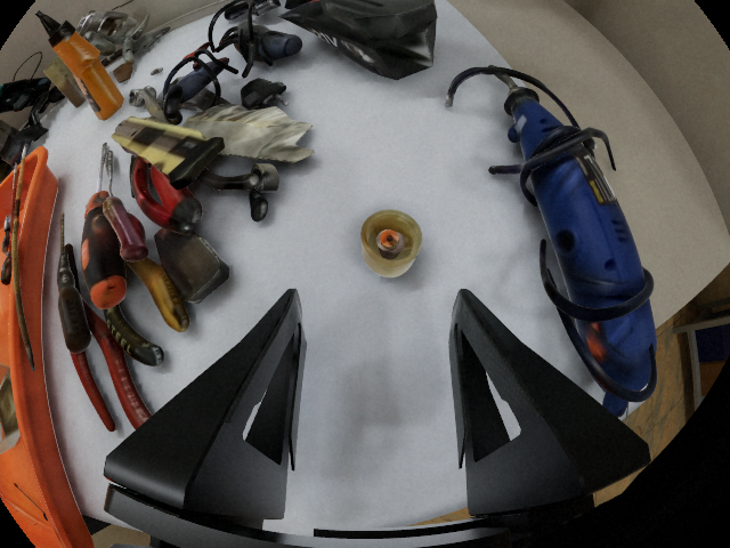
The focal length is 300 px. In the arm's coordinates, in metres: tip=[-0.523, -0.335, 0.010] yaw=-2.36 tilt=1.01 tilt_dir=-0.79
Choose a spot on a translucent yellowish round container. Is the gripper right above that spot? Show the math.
Translucent yellowish round container: at (370, 239)
Where the gripper would land: (373, 317)
Error right in the image ≈ -0.002 m
Error up in the image ≈ 0.041 m
Image right, in the arm's axes = (cos(yaw), sin(yaw)) = (cos(-2.36), sin(-2.36)) = (-0.710, -0.704)
Image up, in the arm's axes = (-sin(yaw), cos(yaw)) = (0.704, -0.710)
Move = error right * image right + error up * image up = -0.002 * (-0.710, -0.704) + 0.041 * (0.704, -0.710) = (0.030, -0.028) m
New position = tip + move = (-0.523, -0.335) + (0.030, -0.028) = (-0.493, -0.363) m
Distance to move = sqrt(0.030^2 + (-0.028)^2) = 0.041 m
Lined up (within 0.02 m)? 0.041 >= 0.02, so no
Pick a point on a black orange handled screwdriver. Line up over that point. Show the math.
Black orange handled screwdriver: at (103, 239)
Where the gripper would land: (373, 317)
Error right in the image ≈ -0.160 m
Error up in the image ≈ 0.036 m
Image right, in the arm's axes = (cos(yaw), sin(yaw)) = (cos(-2.36), sin(-2.36)) = (-0.710, -0.704)
Image up, in the arm's axes = (-sin(yaw), cos(yaw)) = (0.704, -0.710)
Move = error right * image right + error up * image up = -0.160 * (-0.710, -0.704) + 0.036 * (0.704, -0.710) = (0.139, 0.087) m
New position = tip + move = (-0.523, -0.335) + (0.139, 0.087) = (-0.384, -0.248) m
Distance to move = sqrt(0.139^2 + 0.087^2) = 0.164 m
Lined up before moving (within 0.02 m)? 0.164 >= 0.02, so no
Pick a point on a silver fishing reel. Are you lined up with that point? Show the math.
Silver fishing reel: at (128, 41)
Where the gripper would land: (373, 317)
Error right in the image ≈ -0.298 m
Error up in the image ≈ 0.311 m
Image right, in the arm's axes = (cos(yaw), sin(yaw)) = (cos(-2.36), sin(-2.36)) = (-0.710, -0.704)
Image up, in the arm's axes = (-sin(yaw), cos(yaw)) = (0.704, -0.710)
Move = error right * image right + error up * image up = -0.298 * (-0.710, -0.704) + 0.311 * (0.704, -0.710) = (0.431, -0.011) m
New position = tip + move = (-0.523, -0.335) + (0.431, -0.011) = (-0.092, -0.346) m
Distance to move = sqrt(0.431^2 + (-0.011)^2) = 0.431 m
Lined up (within 0.02 m)? 0.431 >= 0.02, so no
